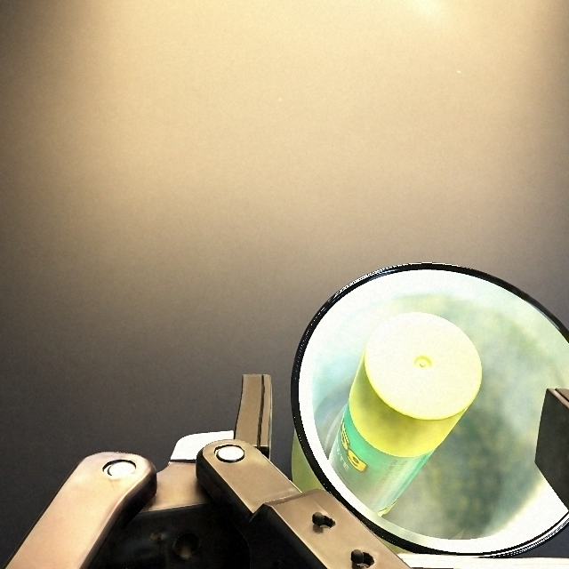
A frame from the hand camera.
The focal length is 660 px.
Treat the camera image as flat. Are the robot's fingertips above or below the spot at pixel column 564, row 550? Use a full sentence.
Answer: The robot's fingertips appear above the spot at pixel column 564, row 550 in the camera image.
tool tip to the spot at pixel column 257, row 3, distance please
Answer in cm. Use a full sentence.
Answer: The distance separating the spot at pixel column 257, row 3 from the fingertips is 33.7 cm.
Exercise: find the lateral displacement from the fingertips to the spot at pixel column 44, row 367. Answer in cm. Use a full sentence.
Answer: Lining my fingers up with the spot at pixel column 44, row 367 takes a sideways move of 13.4 cm left.
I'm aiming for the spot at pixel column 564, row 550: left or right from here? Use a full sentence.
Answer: Horizontally, the spot at pixel column 564, row 550 is offset from the gripper to the right.
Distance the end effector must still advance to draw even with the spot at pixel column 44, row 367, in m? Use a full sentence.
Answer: The approach-axis offset between the TCP and the spot at pixel column 44, row 367 is 0.117 m.
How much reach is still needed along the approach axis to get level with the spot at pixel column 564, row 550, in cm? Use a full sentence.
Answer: For the fingertips to be even with the spot at pixel column 564, row 550, the arm must advance 6.8 cm.
